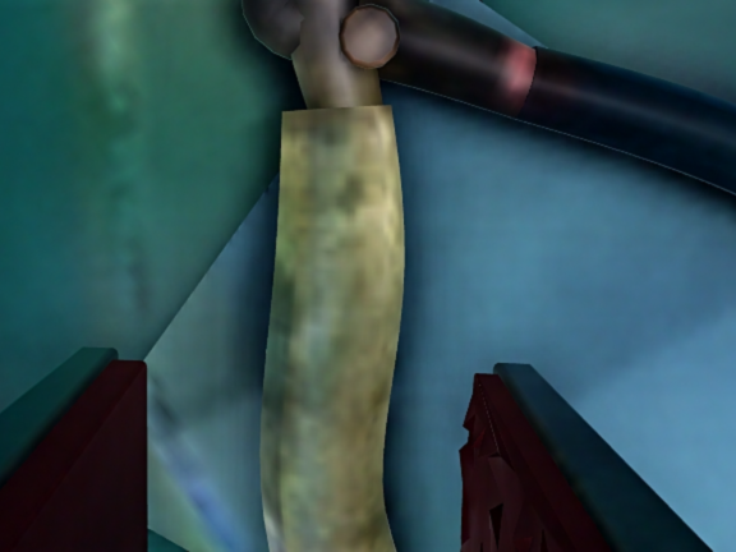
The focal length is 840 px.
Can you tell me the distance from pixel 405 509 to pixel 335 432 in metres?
0.023

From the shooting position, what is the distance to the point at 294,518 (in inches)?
3.62

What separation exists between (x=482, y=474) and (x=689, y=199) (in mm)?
49

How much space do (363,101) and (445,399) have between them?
0.127 ft

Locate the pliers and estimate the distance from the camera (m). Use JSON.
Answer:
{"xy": [451, 50], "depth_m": 0.088}

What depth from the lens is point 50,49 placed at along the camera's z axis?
0.096 metres

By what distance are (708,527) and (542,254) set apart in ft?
0.136

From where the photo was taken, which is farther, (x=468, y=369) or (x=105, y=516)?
(x=468, y=369)

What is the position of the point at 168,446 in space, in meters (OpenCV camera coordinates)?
(-0.025, 0.021, 0.104)

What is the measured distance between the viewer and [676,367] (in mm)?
105

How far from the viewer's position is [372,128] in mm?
86

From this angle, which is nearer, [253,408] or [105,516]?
[105,516]

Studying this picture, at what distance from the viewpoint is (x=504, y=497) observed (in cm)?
6.3

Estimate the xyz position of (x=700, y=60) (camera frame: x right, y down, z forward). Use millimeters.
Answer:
(39, -25, 100)

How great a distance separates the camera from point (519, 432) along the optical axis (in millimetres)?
63

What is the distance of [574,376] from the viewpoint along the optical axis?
0.104 m

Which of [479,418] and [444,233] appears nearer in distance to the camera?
[479,418]

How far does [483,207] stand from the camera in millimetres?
100
